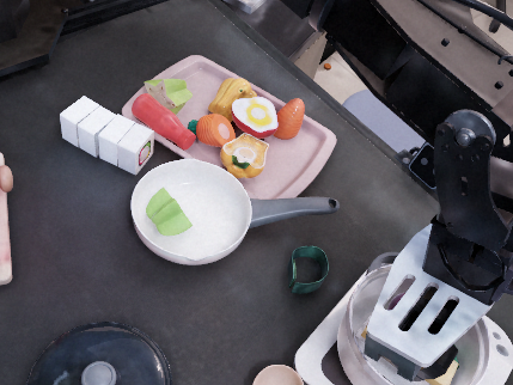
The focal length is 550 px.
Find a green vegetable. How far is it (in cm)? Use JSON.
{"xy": [162, 212], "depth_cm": 50.8}
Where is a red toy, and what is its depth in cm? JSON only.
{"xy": [170, 126], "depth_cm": 59.2}
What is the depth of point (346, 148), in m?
0.660
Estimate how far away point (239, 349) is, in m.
0.490
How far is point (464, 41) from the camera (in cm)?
27.2
